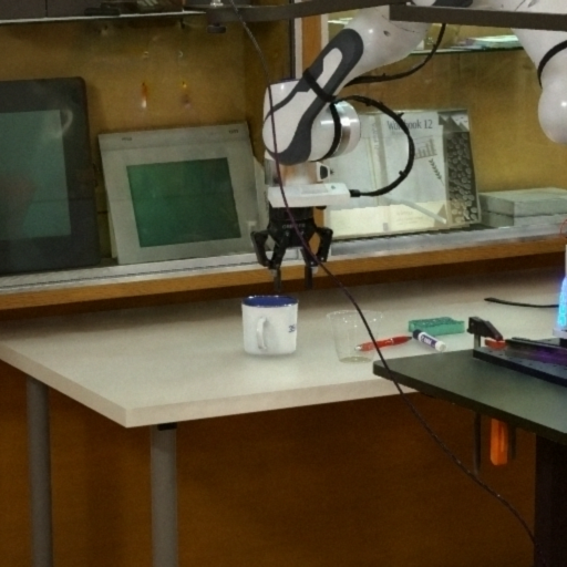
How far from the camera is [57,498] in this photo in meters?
4.307

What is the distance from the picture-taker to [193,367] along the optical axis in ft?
12.315

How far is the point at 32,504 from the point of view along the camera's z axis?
4.130 metres

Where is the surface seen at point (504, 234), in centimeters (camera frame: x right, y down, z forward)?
(42.2, -9.4, 434.3)

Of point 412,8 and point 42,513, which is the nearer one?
point 412,8

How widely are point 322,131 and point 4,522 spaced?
107.8 centimetres

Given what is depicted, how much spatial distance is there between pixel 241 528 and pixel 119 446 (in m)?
0.324

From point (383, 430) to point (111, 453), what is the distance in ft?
1.948

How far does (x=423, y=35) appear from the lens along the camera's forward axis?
11.833 ft

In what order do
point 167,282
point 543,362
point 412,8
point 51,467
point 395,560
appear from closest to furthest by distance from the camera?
point 412,8, point 543,362, point 167,282, point 51,467, point 395,560

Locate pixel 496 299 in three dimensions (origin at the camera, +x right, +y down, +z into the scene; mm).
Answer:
(402, 30, 4291)

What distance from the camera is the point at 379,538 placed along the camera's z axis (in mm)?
4640

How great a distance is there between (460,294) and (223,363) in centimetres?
75.7

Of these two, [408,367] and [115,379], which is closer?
[408,367]

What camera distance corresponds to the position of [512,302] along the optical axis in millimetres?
4259

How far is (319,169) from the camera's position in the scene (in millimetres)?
3853

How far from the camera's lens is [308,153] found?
12.064ft
